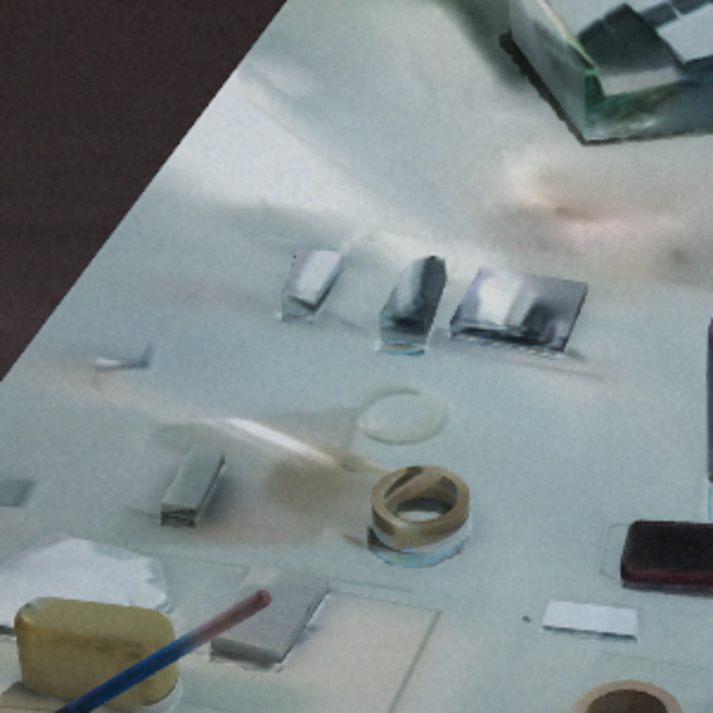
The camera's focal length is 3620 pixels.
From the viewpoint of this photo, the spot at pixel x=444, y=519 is 3.43 m away.
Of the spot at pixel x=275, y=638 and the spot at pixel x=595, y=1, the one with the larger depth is the spot at pixel x=595, y=1.
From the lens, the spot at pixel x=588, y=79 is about 3.96 m away.
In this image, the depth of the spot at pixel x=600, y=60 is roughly 3.96 m.
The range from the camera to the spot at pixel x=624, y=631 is 3.34 m.
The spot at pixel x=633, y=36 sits 3.99 m from the camera.
